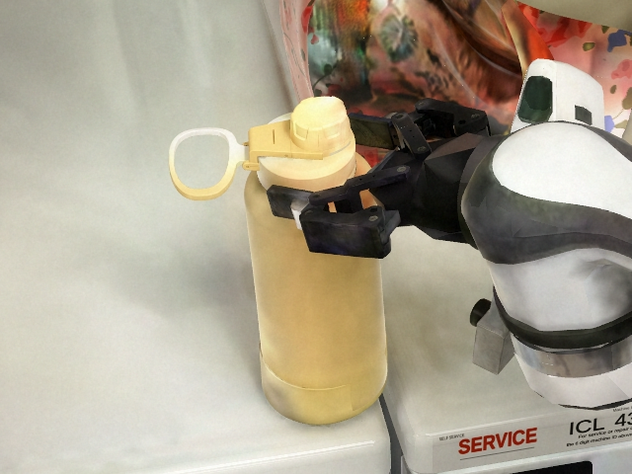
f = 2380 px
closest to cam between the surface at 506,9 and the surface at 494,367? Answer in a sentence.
Of the surface at 506,9 and the surface at 494,367, the lower depth value goes to the surface at 494,367.
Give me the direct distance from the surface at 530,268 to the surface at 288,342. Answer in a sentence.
From the surface at 530,268 to the surface at 288,342 it is 39 centimetres.
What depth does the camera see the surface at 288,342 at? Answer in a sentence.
Seen from the camera, the surface at 288,342 lies at a depth of 168 centimetres.
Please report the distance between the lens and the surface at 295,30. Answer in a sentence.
The camera is separated from the surface at 295,30 by 192 centimetres.
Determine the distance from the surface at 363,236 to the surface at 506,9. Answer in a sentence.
The Euclidean distance from the surface at 363,236 to the surface at 506,9 measures 40 centimetres.
